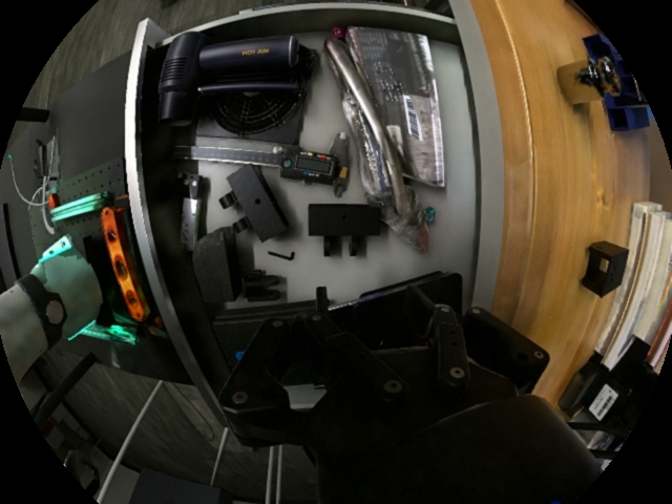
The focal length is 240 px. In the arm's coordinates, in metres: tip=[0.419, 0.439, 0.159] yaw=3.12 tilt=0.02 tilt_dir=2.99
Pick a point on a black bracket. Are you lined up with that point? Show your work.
Black bracket: at (326, 218)
Going straight down, the gripper lands at: (345, 248)
Offset right in the picture ≈ -0.025 m
Offset up in the picture ≈ 0.040 m
Picture right, in the arm's axes = (cos(yaw), sin(yaw)) = (cos(3.12), sin(3.12)) = (-1.000, 0.022)
Picture up, in the arm's axes = (-sin(yaw), cos(yaw)) = (-0.022, -1.000)
Move = offset right · picture right + offset up · picture up = -0.025 · (-1.000, 0.022) + 0.040 · (-0.022, -1.000) = (0.024, -0.041) m
New position = tip + move = (0.419, 0.439) + (0.024, -0.041) = (0.443, 0.398) m
Length of the move = √(0.024² + (-0.041)²) = 0.048 m
Lined up (within 0.02 m)? 0.048 ≥ 0.02, so no
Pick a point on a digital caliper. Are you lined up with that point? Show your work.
Digital caliper: at (294, 156)
Going straight down, the gripper lands at: (345, 248)
Offset right in the picture ≈ -0.059 m
Offset up in the picture ≈ 0.106 m
Picture right, in the arm's axes = (cos(yaw), sin(yaw)) = (cos(3.12), sin(3.12)) = (-1.000, 0.022)
Picture up, in the arm's axes = (-sin(yaw), cos(yaw)) = (-0.022, -1.000)
Move = offset right · picture right + offset up · picture up = -0.059 · (-1.000, 0.022) + 0.106 · (-0.022, -1.000) = (0.057, -0.107) m
New position = tip + move = (0.419, 0.439) + (0.057, -0.107) = (0.476, 0.332) m
Length of the move = √(0.057² + (-0.107)²) = 0.121 m
Lined up (within 0.02 m)? 0.121 ≥ 0.02, so no
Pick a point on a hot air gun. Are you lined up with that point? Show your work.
Hot air gun: at (182, 67)
Going straight down, the gripper lands at: (345, 248)
Offset right in the picture ≈ -0.180 m
Offset up in the picture ≈ 0.209 m
Picture right, in the arm's axes = (cos(yaw), sin(yaw)) = (cos(3.12), sin(3.12)) = (-1.000, 0.022)
Picture up, in the arm's axes = (-sin(yaw), cos(yaw)) = (-0.022, -1.000)
Move = offset right · picture right + offset up · picture up = -0.180 · (-1.000, 0.022) + 0.209 · (-0.022, -1.000) = (0.175, -0.213) m
New position = tip + move = (0.419, 0.439) + (0.175, -0.213) = (0.594, 0.226) m
Length of the move = √(0.175² + (-0.213)²) = 0.276 m
Lined up (within 0.02 m)? 0.276 ≥ 0.02, so no
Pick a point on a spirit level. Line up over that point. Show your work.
Spirit level: at (126, 277)
Going straight down, the gripper lands at: (345, 248)
Offset right in the picture ≈ -0.359 m
Offset up in the picture ≈ -0.055 m
Picture right, in the arm's axes = (cos(yaw), sin(yaw)) = (cos(3.12), sin(3.12)) = (-1.000, 0.022)
Picture up, in the arm's axes = (-sin(yaw), cos(yaw)) = (-0.022, -1.000)
Move = offset right · picture right + offset up · picture up = -0.359 · (-1.000, 0.022) + (-0.055) · (-0.022, -1.000) = (0.360, 0.047) m
New position = tip + move = (0.419, 0.439) + (0.360, 0.047) = (0.779, 0.486) m
Length of the move = √(0.360² + 0.047²) = 0.363 m
Lined up already (within 0.02 m)? 0.363 ≥ 0.02, so no
